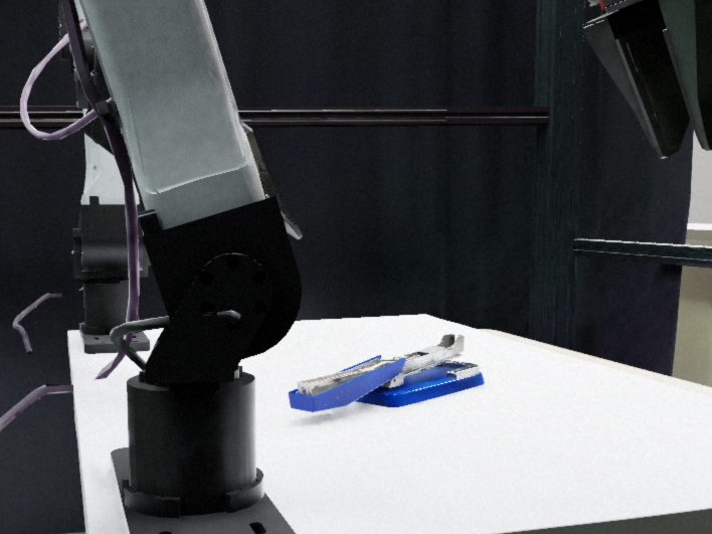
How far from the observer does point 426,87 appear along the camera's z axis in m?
2.310

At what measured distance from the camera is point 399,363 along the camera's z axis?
68.6 cm

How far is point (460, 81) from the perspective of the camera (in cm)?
237.6

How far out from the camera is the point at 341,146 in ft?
7.261

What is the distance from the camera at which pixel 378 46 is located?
2.266 metres

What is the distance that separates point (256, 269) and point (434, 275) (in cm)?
198.2

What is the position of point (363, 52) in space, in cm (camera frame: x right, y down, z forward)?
(1.8, -53.9, 223.9)

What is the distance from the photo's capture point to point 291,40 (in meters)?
2.155

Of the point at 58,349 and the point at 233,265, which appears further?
the point at 58,349

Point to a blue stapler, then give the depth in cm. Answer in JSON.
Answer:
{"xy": [408, 369], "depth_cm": 70.5}

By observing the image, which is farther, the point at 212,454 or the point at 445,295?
the point at 445,295

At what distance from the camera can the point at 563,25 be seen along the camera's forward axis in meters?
2.058

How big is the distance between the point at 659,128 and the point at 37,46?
1.808 meters

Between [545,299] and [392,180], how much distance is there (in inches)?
19.89

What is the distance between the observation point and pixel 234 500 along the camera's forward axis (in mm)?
401

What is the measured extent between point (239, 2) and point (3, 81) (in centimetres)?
57.2

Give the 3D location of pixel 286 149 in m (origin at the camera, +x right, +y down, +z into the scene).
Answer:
(-0.173, -0.290, 2.172)

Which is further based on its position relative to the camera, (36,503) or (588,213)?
(588,213)
